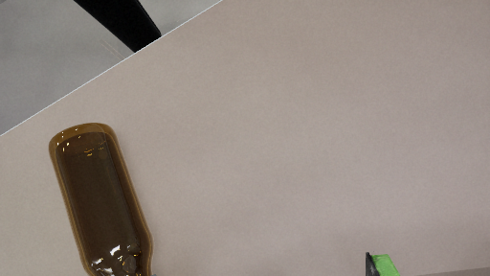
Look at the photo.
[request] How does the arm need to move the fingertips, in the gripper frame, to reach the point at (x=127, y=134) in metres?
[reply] Left by 0.113 m / up by 0.005 m / forward by 0.180 m
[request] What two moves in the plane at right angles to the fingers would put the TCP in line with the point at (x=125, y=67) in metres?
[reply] Left by 0.120 m / up by 0.060 m
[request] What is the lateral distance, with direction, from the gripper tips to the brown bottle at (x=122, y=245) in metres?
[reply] Left by 0.094 m
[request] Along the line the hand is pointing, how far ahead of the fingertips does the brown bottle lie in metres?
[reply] 0.090 m
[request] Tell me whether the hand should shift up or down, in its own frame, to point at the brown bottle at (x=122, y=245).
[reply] Down
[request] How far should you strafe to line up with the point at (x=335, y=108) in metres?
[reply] Right by 0.064 m
